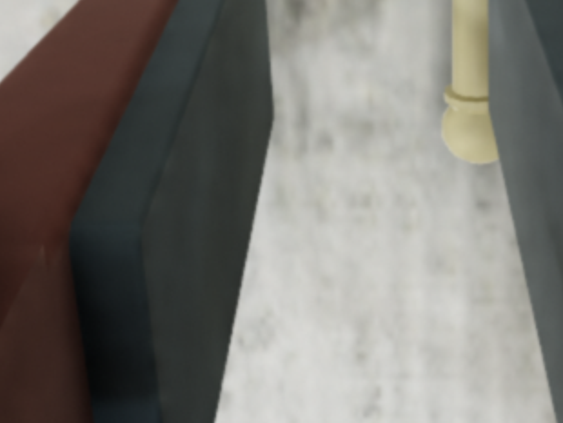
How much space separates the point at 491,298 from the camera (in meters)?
0.136

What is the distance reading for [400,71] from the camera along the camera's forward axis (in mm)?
122

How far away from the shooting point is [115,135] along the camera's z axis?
62mm

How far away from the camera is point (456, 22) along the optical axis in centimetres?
11.5

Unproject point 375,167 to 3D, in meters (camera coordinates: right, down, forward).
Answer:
(0.009, -0.004, 0.128)

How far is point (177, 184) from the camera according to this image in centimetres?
6.2

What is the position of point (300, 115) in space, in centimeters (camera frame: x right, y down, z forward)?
(0.2, -1.0, 12.6)

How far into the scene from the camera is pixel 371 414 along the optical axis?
145 mm

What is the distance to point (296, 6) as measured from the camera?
120mm

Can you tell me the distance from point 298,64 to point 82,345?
0.233 ft

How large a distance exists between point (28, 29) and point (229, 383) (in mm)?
46

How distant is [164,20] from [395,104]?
5.0cm

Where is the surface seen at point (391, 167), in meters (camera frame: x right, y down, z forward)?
(0.011, -0.004, 0.128)

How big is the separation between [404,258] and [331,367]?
0.054 ft

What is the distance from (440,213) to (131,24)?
0.062m

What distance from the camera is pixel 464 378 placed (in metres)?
0.141

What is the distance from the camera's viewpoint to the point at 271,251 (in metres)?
0.135

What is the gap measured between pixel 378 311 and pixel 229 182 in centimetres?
5.8
